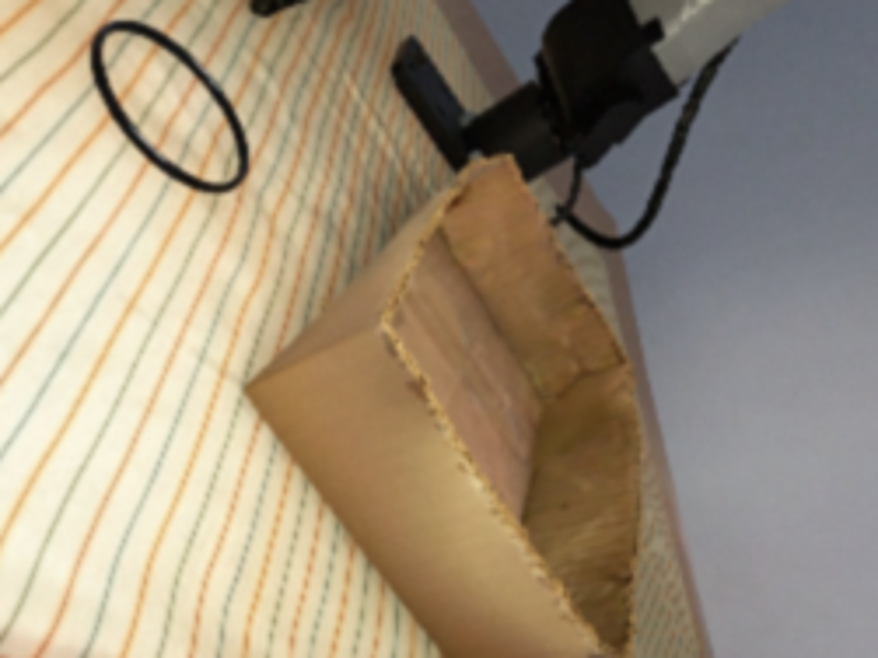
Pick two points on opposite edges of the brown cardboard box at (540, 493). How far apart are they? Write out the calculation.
Actual size ~ 17.7 cm
Endpoints: (367, 262), (636, 621)
Apparent size = sqrt((636 - 367)**2 + (621 - 262)**2) = 449 px
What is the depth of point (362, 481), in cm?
24.7
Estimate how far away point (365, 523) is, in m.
0.256
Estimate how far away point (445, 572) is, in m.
0.254
